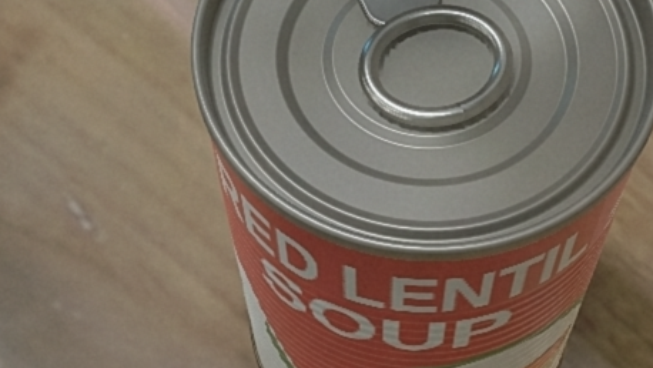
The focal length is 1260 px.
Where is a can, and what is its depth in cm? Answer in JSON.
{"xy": [475, 7], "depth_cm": 18.5}
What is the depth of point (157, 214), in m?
0.279
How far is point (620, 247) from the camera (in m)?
0.275
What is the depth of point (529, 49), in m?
0.182
